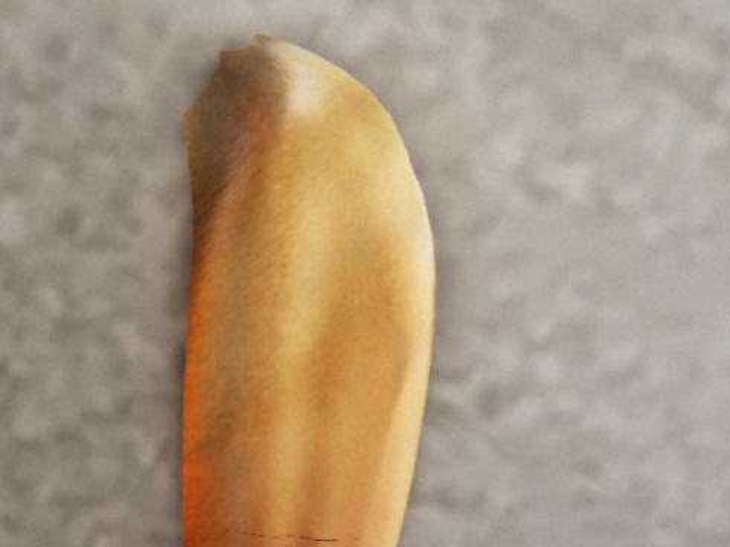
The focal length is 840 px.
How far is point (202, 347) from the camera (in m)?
0.277
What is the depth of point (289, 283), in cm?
25.7
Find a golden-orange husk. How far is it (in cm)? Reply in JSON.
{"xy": [305, 133], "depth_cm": 25.1}
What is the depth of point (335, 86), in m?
0.254
